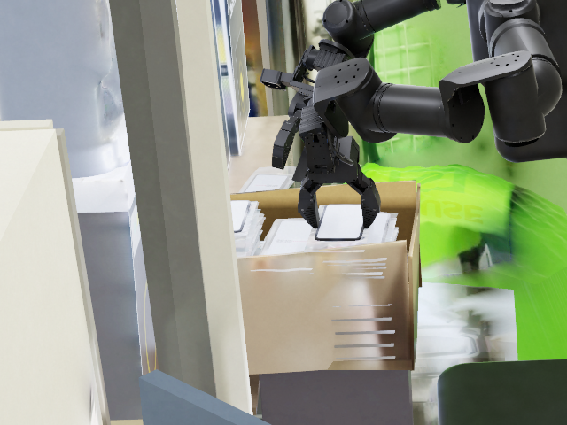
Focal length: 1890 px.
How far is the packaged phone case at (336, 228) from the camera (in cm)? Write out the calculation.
Real size ≈ 9.8 cm
Edge pixels: (311, 228), (370, 228)
Apparent size = 370 - 311 = 59 px
Distance from the camera = focal length × real size / apparent size = 1890 × 9.8 / 59 = 313.9 cm
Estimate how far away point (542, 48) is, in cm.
288.0
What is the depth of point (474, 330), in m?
4.009
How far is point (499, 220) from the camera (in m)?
4.258
